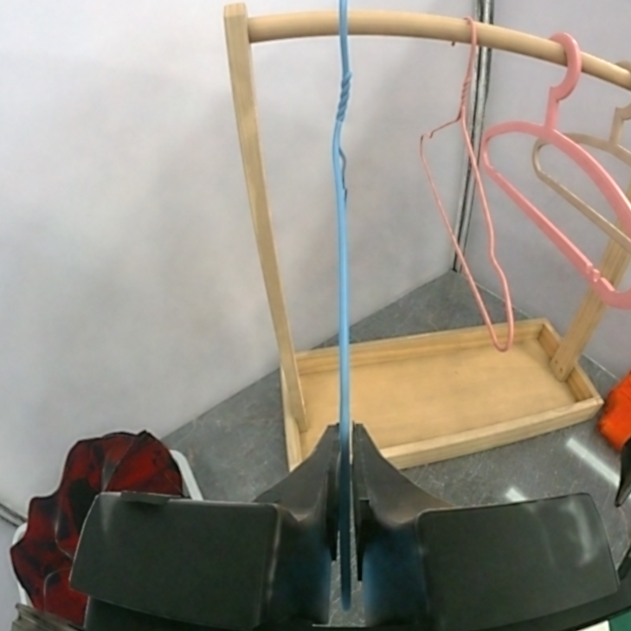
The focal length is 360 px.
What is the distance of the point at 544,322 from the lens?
0.658 metres

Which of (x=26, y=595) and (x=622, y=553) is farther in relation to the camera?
(x=622, y=553)

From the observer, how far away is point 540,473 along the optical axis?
1.526 ft

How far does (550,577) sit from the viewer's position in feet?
0.067

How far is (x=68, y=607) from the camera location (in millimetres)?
263

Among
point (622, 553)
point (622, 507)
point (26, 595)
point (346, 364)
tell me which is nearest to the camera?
point (346, 364)

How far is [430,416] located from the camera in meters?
0.575

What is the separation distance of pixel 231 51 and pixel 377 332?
610 millimetres

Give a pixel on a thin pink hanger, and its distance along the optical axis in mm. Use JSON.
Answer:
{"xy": [467, 80], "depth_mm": 257}

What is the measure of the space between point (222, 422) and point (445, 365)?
1.421 ft

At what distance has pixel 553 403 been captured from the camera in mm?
558

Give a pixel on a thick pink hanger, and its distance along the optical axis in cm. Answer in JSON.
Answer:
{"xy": [626, 215], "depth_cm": 19.8}

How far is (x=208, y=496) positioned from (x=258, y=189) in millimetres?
457

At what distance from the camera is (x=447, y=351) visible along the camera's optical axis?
0.679m

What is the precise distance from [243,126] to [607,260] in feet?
1.800

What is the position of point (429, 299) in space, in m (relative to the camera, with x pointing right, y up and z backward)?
(0.269, 0.043, -0.821)

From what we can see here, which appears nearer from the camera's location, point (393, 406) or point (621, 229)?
point (621, 229)

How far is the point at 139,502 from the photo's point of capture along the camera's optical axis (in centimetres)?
3.0

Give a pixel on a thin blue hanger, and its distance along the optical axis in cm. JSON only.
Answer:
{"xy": [344, 425], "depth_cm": 13.0}

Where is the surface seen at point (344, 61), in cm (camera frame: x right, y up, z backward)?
(1.2, 13.6, -15.9)
